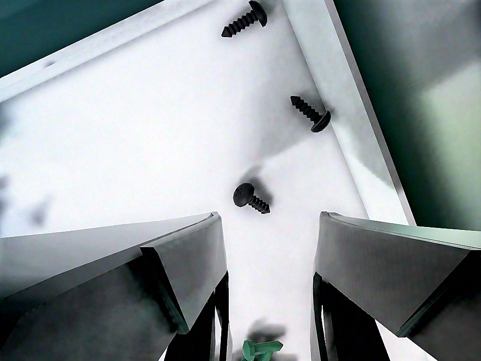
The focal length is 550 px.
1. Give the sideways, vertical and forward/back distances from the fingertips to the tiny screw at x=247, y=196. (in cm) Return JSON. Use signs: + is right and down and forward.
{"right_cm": -0.3, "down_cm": -0.2, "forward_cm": 1.9}
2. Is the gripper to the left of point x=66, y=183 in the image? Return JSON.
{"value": false}
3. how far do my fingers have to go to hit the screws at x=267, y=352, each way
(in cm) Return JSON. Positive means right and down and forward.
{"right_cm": 0.2, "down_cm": 3.6, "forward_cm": 1.8}
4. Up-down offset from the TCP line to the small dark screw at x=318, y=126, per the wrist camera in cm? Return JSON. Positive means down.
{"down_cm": -1.6}
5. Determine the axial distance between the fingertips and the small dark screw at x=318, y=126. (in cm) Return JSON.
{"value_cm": 2.4}
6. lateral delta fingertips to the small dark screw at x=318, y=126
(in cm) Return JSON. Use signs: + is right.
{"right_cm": 1.2}
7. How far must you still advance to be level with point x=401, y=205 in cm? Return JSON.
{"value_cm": 1.5}
